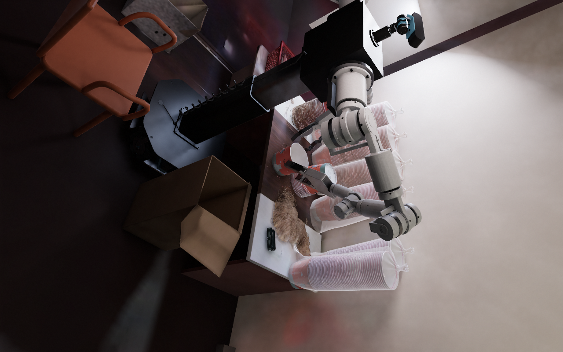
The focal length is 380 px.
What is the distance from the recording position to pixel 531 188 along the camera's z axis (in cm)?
170.9

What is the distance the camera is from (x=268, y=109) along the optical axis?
1845 mm

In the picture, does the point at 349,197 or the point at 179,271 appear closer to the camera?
the point at 349,197

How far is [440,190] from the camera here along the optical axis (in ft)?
6.489

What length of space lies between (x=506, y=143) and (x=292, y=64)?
1138 mm

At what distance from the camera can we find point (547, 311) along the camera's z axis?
1439mm

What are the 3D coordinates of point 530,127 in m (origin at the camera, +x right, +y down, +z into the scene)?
(1.205, -0.236, 1.861)

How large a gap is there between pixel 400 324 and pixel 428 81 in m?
1.499

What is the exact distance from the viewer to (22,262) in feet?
5.086

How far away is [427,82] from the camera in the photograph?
7.984 feet

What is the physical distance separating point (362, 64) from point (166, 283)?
1.493 metres

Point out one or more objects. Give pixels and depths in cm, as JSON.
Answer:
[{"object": "open cardboard box", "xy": [174, 212], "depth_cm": 170.1}, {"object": "orange chair", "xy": [89, 53], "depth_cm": 157.2}]

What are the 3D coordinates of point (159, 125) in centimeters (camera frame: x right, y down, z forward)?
(-62.0, -25.9, 195.9)

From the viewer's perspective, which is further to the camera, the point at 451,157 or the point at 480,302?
the point at 451,157

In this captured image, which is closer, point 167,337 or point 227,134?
point 167,337

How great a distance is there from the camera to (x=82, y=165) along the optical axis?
1.848 metres

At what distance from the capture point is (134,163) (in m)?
2.088

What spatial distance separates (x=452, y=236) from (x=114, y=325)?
1631 millimetres
